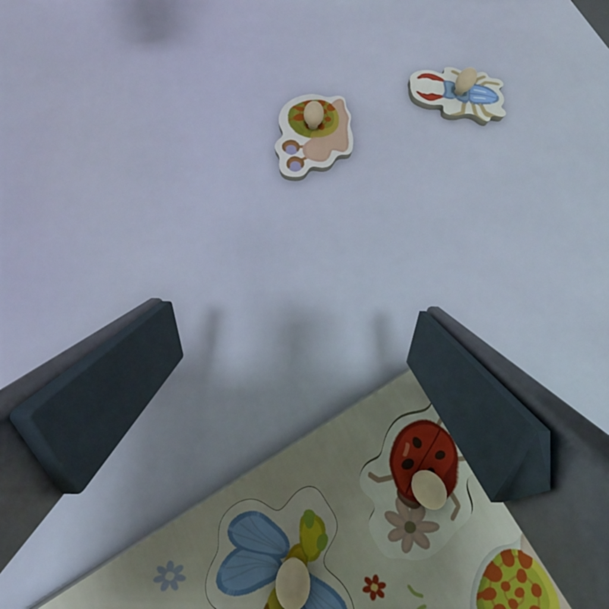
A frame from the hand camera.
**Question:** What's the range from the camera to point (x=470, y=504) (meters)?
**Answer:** It's about 0.101 meters away.

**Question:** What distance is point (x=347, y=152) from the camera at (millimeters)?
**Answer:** The depth is 151 millimeters.

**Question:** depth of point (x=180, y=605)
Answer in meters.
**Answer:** About 0.088 meters.

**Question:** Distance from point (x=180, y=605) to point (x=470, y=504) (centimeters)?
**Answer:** Just about 12.0 centimeters.

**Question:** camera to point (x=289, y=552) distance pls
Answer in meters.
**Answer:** Estimated at 0.094 meters.

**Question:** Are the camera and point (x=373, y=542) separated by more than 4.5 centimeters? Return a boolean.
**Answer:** true

